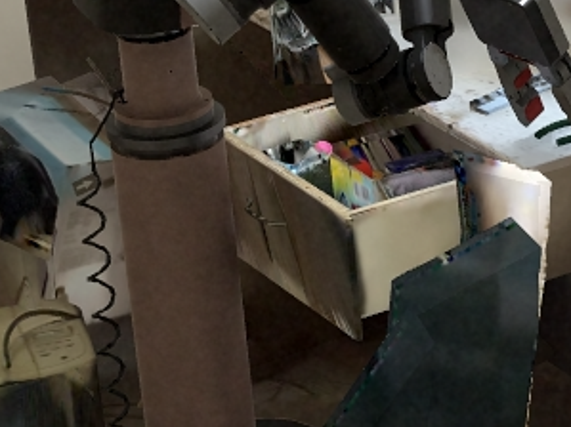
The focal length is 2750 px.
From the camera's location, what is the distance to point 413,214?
12.014ft

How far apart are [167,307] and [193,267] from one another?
0.234 ft

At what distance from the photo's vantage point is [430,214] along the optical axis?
3675 millimetres

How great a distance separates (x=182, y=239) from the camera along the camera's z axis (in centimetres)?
373.8

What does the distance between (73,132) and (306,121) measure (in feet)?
2.806

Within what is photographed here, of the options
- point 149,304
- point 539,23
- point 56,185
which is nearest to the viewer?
point 539,23

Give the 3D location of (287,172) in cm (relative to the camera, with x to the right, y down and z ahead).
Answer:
(0.3, -5.6, 377.2)

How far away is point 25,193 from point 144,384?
764mm

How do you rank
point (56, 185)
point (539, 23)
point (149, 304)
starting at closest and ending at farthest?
point (539, 23)
point (149, 304)
point (56, 185)

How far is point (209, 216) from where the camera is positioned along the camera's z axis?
374.3cm

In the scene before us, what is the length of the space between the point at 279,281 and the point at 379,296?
21.6cm

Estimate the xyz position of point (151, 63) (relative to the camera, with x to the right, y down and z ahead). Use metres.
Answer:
(-0.178, -0.200, 3.664)

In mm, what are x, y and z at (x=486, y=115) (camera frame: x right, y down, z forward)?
(282, -139, 3864)

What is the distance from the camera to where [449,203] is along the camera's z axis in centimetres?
368.4

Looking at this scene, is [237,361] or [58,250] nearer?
[237,361]

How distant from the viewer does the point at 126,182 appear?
372.9 centimetres

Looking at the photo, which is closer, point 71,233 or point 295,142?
point 295,142

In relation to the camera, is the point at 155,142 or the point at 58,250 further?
the point at 58,250

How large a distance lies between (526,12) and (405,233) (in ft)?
1.177

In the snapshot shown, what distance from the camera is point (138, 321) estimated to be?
3827mm

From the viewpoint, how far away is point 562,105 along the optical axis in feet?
11.890

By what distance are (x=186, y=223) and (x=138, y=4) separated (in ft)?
1.132

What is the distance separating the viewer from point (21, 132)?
477.1cm
